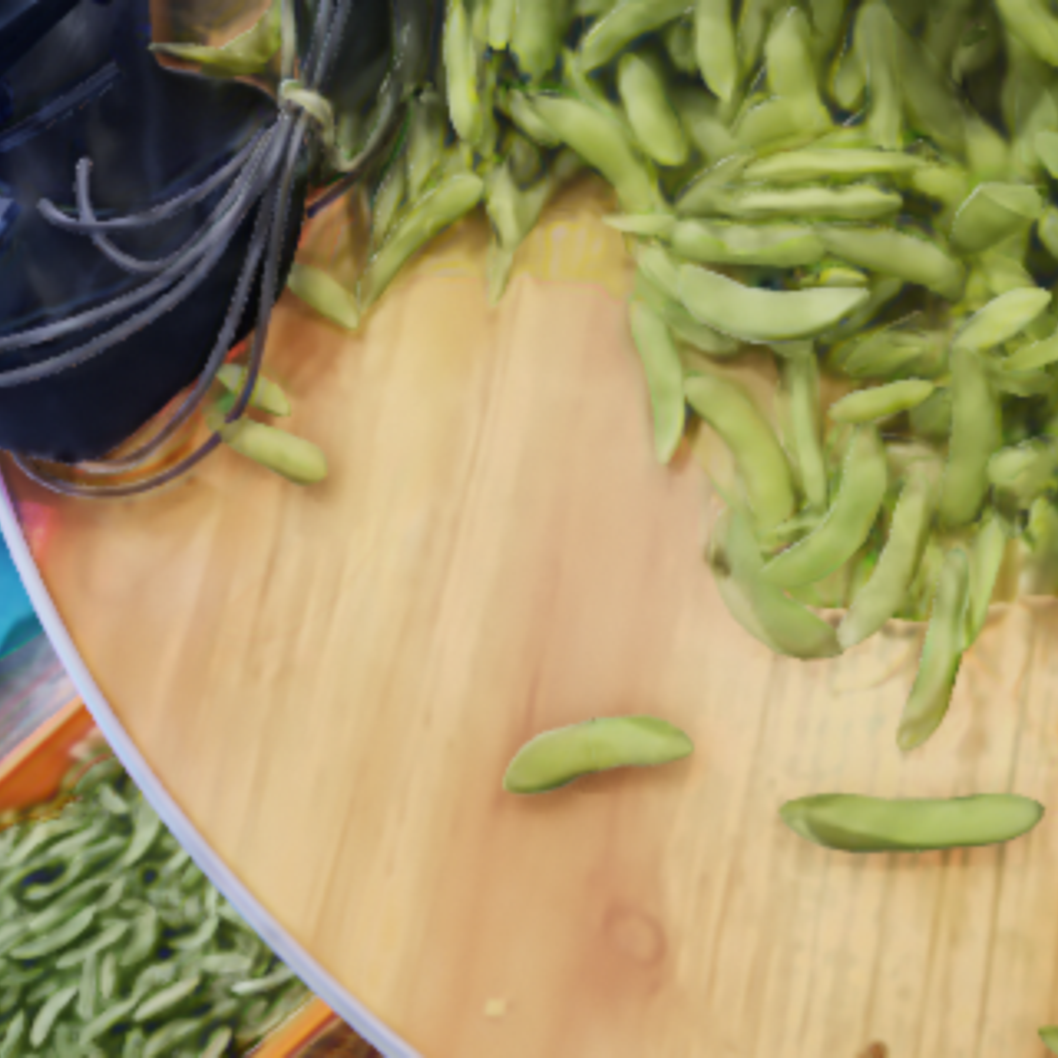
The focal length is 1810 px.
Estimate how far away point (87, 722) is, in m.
1.252
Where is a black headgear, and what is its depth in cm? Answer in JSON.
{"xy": [114, 272], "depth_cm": 58.9}
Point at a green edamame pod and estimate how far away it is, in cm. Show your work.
Pixel: (943, 831)
Opposite edges: (916, 825), (1041, 817)
Apparent span = √((1041 - 916)² + (825 - 817)²) = 125 px
Physical span ≈ 2.9 cm
Depth = focal length · physical span / apparent span = 1810 · 2.9 / 125 = 42.0 cm
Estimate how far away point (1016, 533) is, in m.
0.463
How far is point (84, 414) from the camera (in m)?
0.592
